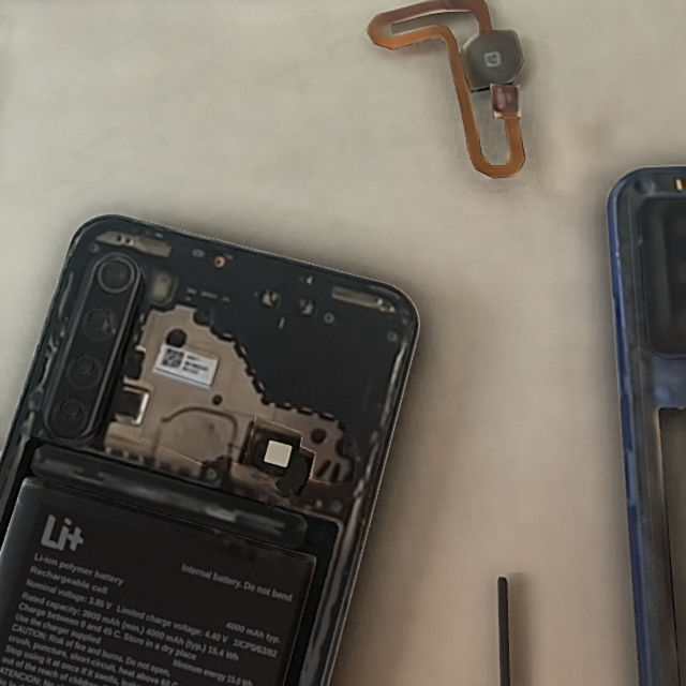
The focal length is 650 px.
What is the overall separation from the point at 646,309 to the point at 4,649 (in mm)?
141

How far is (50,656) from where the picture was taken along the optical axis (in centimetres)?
12.5

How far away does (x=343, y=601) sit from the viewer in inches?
4.93

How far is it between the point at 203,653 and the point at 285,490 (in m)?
0.034

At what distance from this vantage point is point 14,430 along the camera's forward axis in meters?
0.131

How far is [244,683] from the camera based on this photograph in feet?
0.406

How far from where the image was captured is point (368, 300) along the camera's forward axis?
133 millimetres

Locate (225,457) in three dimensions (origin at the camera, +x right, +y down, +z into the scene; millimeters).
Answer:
(-23, 23, 129)

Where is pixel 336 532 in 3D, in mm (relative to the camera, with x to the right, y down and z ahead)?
(-1, 38, 132)

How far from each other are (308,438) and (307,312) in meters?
0.025

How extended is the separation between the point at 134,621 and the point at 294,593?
0.102 ft

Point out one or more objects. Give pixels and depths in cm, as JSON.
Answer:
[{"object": "orange flex cable", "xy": [482, 55], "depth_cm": 14.5}]

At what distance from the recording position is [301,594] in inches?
4.95

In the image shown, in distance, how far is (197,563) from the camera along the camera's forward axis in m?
0.127

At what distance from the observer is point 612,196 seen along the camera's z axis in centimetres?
13.6
